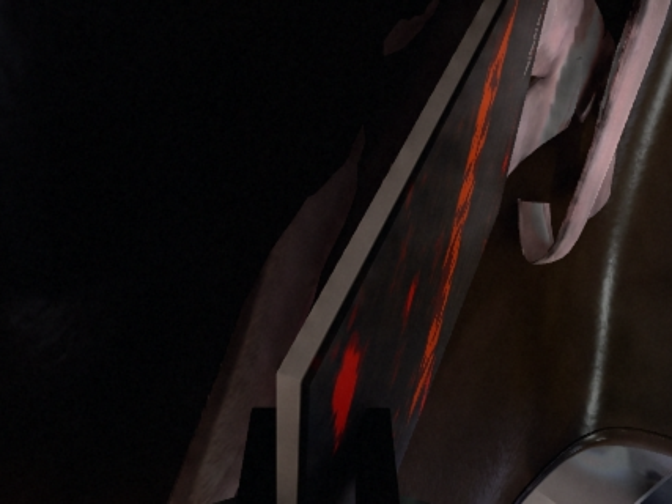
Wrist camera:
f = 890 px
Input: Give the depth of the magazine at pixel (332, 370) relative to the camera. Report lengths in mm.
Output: 128
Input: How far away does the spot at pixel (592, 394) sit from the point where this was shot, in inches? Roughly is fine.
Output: 20
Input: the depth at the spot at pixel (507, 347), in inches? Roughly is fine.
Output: 18
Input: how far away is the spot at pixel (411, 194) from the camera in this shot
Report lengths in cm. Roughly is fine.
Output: 15
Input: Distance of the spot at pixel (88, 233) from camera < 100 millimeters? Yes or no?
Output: no
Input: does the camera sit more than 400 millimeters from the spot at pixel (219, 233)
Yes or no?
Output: no
